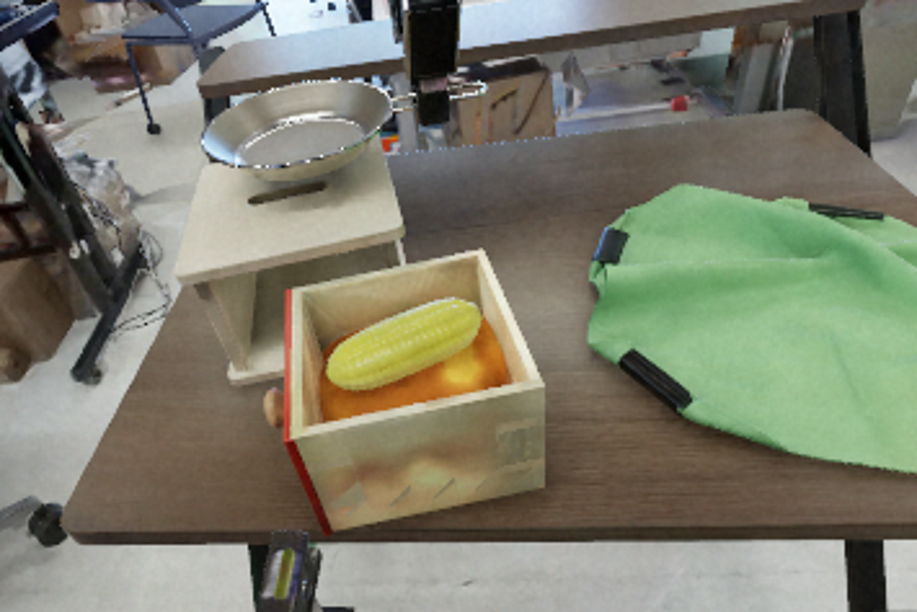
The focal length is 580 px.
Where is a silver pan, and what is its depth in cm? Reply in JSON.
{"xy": [244, 132], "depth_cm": 44.6}
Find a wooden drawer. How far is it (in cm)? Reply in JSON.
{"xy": [381, 458], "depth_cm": 29.6}
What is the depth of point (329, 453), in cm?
28.9
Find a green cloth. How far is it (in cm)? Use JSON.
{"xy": [853, 339], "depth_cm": 36.8}
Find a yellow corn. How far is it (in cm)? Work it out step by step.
Pixel: (443, 326)
Endpoints: (328, 374), (480, 314)
Span in pixels = √((480 - 328)² + (374 - 314)²) = 163 px
Real span ≈ 9.2 cm
Depth = focal length × real span / span in pixels = 580 × 9.2 / 163 = 32.7 cm
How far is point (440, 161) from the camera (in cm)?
65.3
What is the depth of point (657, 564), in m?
0.936
